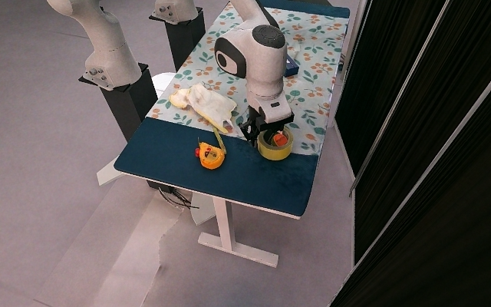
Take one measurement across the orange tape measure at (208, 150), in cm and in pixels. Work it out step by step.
Real size ≈ 8.7 cm
Edges: (197, 156), (223, 143)
Size in the image = √((223 − 197)² + (156 − 143)²) = 29 px
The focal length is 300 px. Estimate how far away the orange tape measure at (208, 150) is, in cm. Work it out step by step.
Depth = focal length × real size ÷ size in the image = 300 × 8.7 ÷ 29 = 90.0 cm
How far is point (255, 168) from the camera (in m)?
0.870
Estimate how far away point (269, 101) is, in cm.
68.9
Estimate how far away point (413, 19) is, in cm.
103.7
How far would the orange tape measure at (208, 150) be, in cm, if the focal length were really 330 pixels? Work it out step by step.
Depth = focal length × real size ÷ size in the image = 330 × 8.7 ÷ 29 = 99.0 cm
